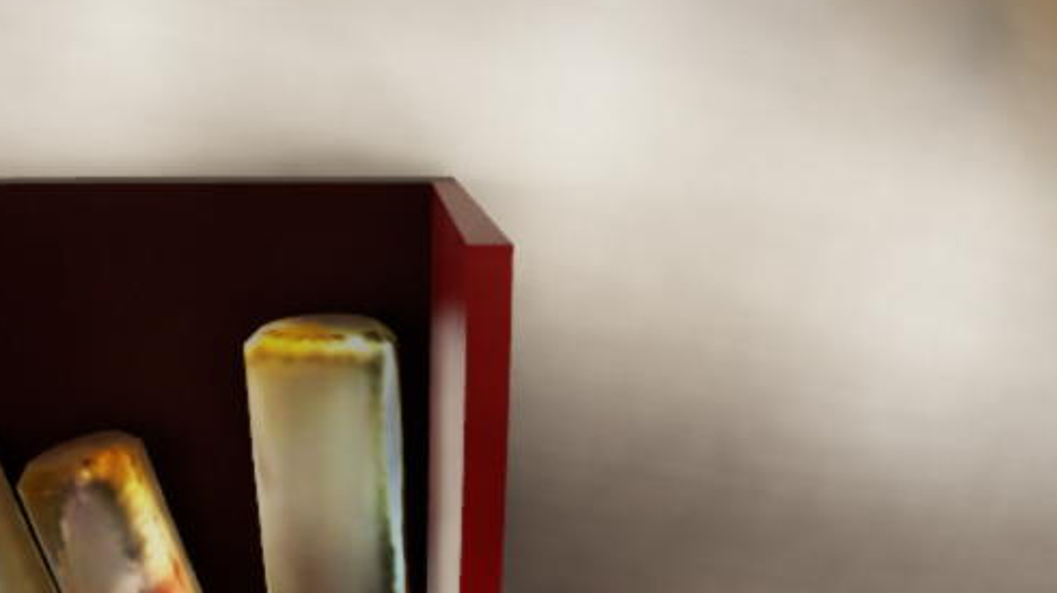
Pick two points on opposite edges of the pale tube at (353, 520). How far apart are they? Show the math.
Real span ≈ 2.1 cm
Opposite edges: (261, 528), (405, 516)
Span in pixels = √((405 - 261)² + (528 - 516)²) = 144 px
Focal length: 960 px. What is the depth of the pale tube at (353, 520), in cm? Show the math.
Depth = focal length × real span / span in pixels = 960 × 2.1 / 144 = 14.0 cm
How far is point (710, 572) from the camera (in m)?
0.17
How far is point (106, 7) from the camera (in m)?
0.15
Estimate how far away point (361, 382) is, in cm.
12.8
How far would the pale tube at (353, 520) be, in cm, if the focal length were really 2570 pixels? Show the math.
Depth = focal length × real span / span in pixels = 2570 × 2.1 / 144 = 37.5 cm
